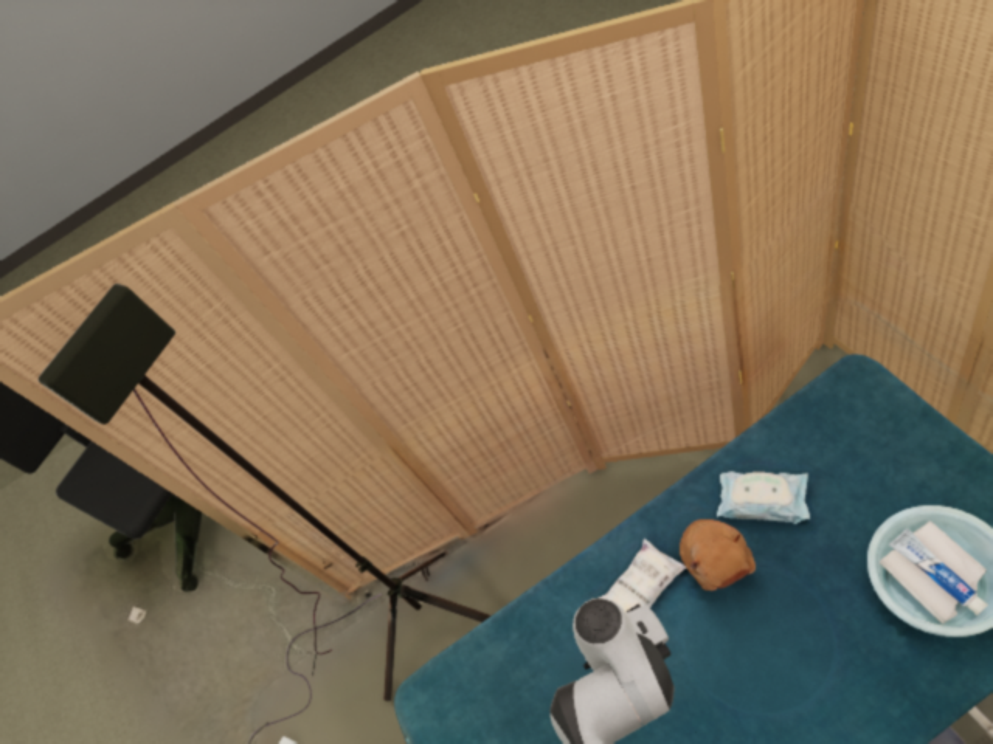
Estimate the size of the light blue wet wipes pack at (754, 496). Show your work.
Actual span ≈ 17.9 cm
Edge pixels: (721, 496), (805, 498)
Span in the image = √((805 - 721)² + (498 - 496)²) = 84 px
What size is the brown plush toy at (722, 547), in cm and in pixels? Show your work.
Actual span ≈ 13.6 cm
Edge pixels: (686, 567), (742, 536)
Span in the image = √((742 - 686)² + (567 - 536)²) = 64 px
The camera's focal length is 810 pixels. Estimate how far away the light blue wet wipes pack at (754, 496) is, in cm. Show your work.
Depth = focal length × actual span / span in the image = 810 × 17.9 / 84 = 172.6 cm
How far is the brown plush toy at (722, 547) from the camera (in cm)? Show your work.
Depth = focal length × actual span / span in the image = 810 × 13.6 / 64 = 172.1 cm
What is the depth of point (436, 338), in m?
2.027
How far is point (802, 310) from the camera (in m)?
2.473
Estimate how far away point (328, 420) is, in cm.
210.2
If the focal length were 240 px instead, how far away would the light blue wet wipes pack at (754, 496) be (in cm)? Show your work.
Depth = focal length × actual span / span in the image = 240 × 17.9 / 84 = 51.1 cm
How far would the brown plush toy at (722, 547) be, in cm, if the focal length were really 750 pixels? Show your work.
Depth = focal length × actual span / span in the image = 750 × 13.6 / 64 = 159.4 cm
